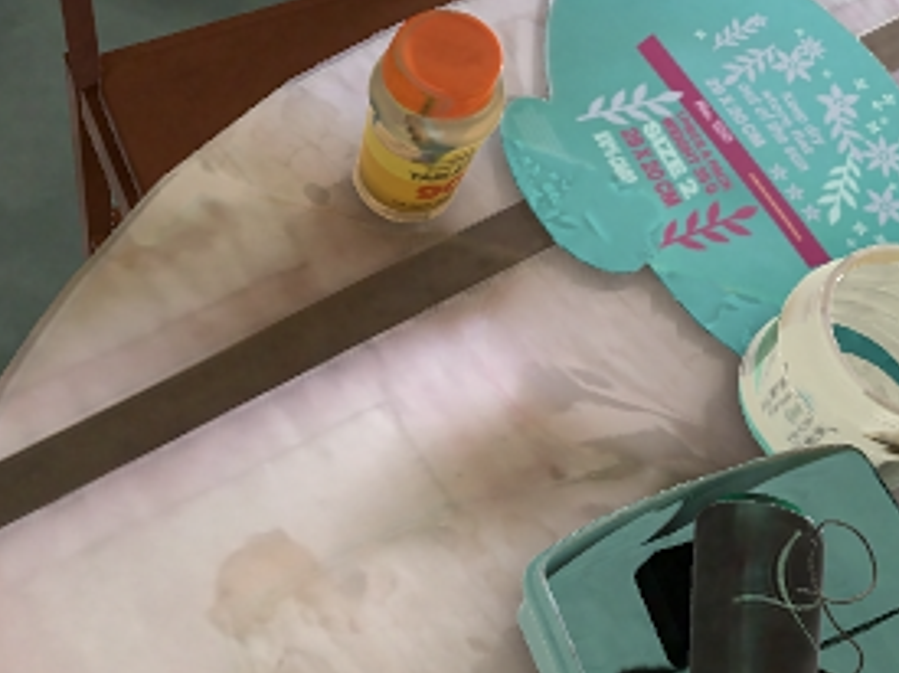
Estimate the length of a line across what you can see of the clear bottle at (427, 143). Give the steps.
Physical span ≈ 5.0 cm
Edge pixels: (363, 131), (474, 153)
Apparent span = √((474 - 363)² + (153 - 131)²) = 113 px
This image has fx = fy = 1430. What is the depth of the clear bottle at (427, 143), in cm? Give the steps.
Depth = focal length · physical span / apparent span = 1430 · 5.0 / 113 = 63.3 cm
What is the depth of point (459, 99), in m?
0.589
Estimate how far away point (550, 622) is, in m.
0.536
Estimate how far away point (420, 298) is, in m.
0.661
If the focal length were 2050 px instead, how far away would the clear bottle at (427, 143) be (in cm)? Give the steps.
Depth = focal length · physical span / apparent span = 2050 · 5.0 / 113 = 90.7 cm
